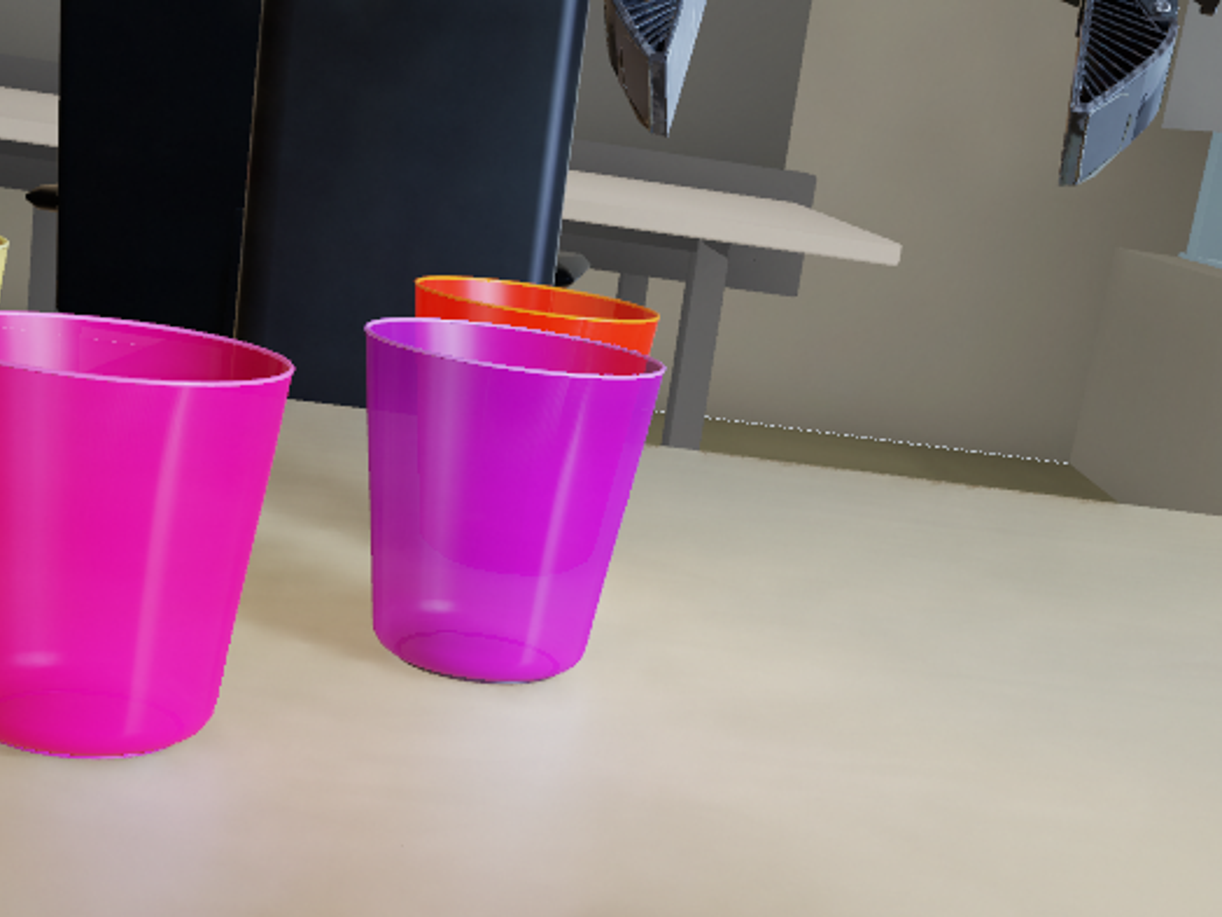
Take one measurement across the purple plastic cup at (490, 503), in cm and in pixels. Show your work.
Real size ≈ 6.5 cm
Opposite edges: (368, 486), (622, 522)
Apparent size = √((622 − 368)² + (522 − 486)²) = 257 px
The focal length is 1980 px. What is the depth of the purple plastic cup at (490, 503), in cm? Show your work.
Distance from the camera = focal length × real size ÷ apparent size = 1980 × 6.5 ÷ 257 = 50.1 cm
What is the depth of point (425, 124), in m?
0.920
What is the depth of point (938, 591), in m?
0.695
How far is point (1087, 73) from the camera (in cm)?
52.1
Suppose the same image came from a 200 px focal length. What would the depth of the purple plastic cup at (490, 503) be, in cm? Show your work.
Distance from the camera = focal length × real size ÷ apparent size = 200 × 6.5 ÷ 257 = 5.1 cm
